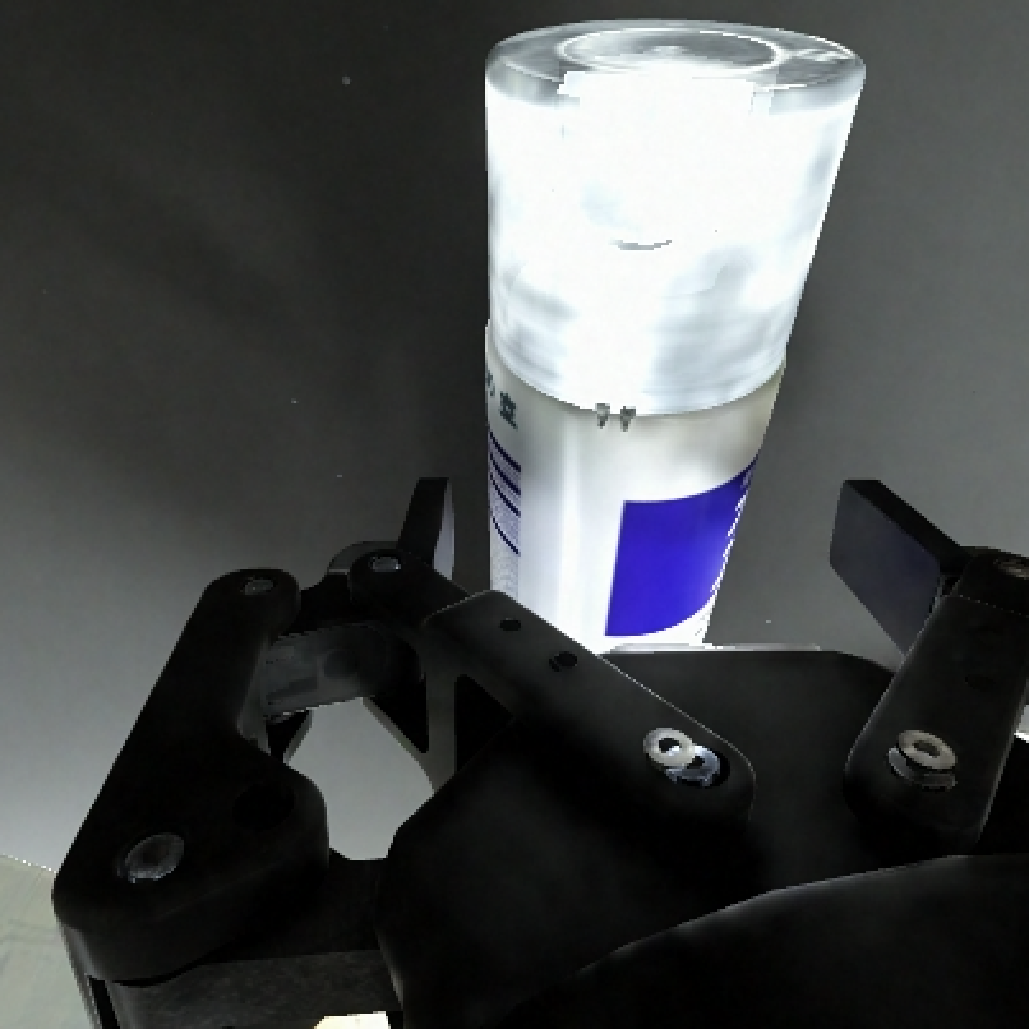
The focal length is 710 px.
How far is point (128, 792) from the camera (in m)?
0.071
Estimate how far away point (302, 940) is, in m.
0.066
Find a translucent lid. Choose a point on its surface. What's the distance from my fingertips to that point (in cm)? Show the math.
Where the fingertips would meet: pixel (631, 492), depth ≈ 17.1 cm
Translucent lid: pixel (634, 233), depth ≈ 11.3 cm
Forward = object depth - fingertip depth = 11.3 - 17.1 = -5.8 cm
Right of the fingertips ≈ -1.0 cm
Down from the fingertips ≈ -4.4 cm
Total distance = sqrt(forward^2 + right^2 + down^2) = sqrt((-5.8)^2 + (-1.0)^2 + (-4.4)^2) = 7.3 cm
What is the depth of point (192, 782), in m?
0.072
